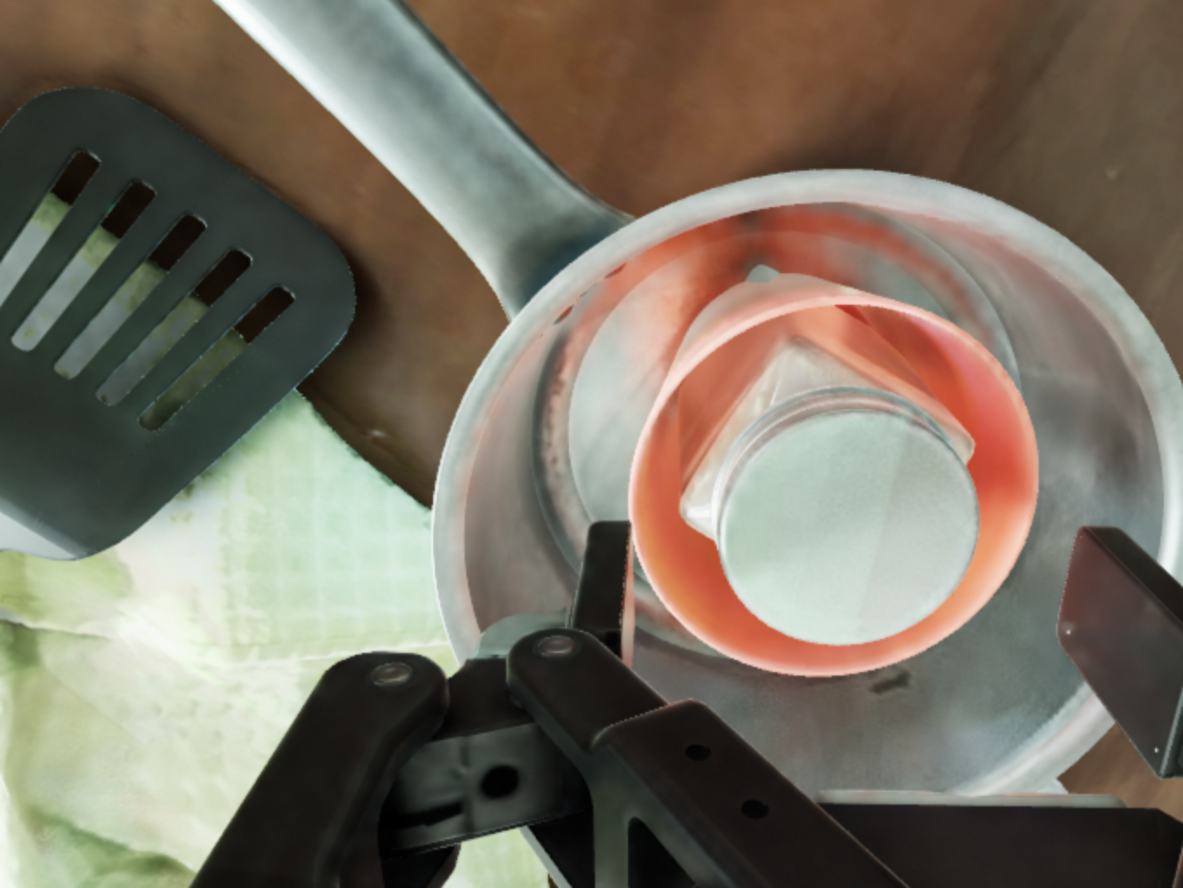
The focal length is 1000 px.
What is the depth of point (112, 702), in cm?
28.7
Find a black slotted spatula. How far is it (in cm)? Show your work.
Pixel: (39, 427)
Edges: (169, 120), (169, 503)
Size in pixels = 503 - 120 = 383 px
Real size ≈ 9.4 cm
Distance = focal length × real size / size in pixels = 1000 × 9.4 / 383 = 24.5 cm
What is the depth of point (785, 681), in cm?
28.2
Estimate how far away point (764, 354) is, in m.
0.189
